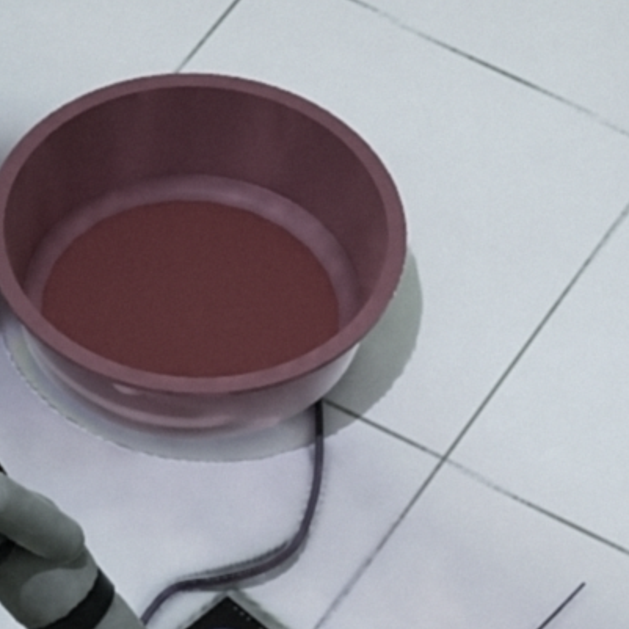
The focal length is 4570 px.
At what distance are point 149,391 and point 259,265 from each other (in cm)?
25.7

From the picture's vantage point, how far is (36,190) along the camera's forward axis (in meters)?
3.763

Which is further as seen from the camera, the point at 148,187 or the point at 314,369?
the point at 148,187

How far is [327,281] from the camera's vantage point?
380.2 centimetres

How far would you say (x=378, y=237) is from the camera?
3734 mm

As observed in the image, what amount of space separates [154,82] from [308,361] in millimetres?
320

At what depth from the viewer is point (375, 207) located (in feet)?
12.273

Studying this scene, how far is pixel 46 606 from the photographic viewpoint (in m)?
3.029

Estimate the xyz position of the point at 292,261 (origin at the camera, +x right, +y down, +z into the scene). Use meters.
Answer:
(-0.018, -0.045, 3.814)

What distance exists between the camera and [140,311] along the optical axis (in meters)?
3.769

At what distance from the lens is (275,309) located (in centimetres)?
377.9

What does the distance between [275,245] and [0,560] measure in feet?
2.926

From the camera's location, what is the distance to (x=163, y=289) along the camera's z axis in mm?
3786

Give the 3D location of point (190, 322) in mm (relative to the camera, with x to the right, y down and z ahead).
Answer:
(-102, 6, 3765)

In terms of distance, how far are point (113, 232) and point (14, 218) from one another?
12.2 cm
